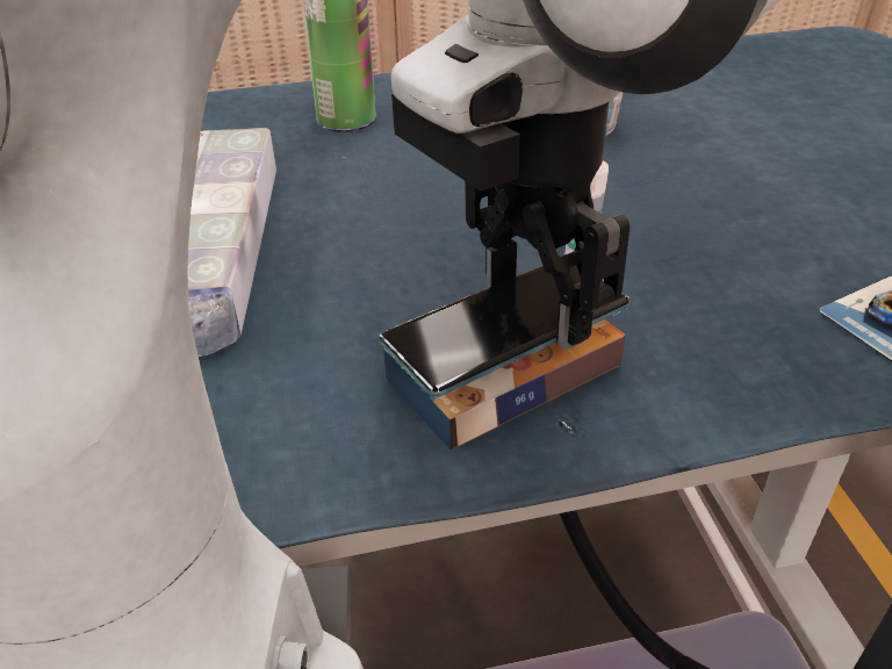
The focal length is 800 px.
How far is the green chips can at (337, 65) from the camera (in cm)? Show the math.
Actual size ≈ 6.8 cm
Opposite edges: (310, 67), (372, 63)
Size in the image = √((372 − 310)² + (67 − 63)²) = 62 px
Distance from the camera = focal length × actual size / size in the image = 800 × 6.8 / 62 = 87.7 cm
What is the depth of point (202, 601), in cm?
28.8
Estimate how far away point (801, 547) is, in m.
1.22
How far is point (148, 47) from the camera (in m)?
0.20
